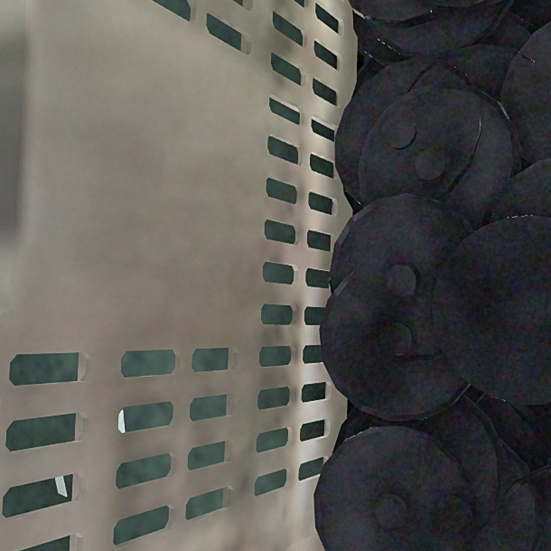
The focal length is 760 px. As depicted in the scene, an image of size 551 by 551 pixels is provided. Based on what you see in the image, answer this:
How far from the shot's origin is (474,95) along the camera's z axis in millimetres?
296

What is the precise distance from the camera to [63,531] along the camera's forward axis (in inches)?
7.97

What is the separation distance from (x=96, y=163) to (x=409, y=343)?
0.150 meters

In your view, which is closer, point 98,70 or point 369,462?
point 98,70

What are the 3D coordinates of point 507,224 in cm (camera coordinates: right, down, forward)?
(8.4, -1.8, 27.5)

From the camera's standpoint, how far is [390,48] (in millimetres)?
335

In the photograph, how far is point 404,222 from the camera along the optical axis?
0.301m

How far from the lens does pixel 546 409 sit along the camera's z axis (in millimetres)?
291

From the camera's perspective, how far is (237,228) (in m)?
0.273

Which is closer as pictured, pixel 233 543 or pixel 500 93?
pixel 233 543

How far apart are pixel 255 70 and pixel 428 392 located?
142mm

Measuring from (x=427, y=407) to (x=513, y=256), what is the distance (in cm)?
7.1

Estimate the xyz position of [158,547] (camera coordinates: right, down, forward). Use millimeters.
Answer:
(-36, 85, 236)

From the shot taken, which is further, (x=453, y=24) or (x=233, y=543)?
(x=453, y=24)

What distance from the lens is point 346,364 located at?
31.7cm

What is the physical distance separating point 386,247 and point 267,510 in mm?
113

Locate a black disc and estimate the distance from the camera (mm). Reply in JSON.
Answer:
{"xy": [541, 282], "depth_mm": 269}

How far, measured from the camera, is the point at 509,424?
0.306 meters
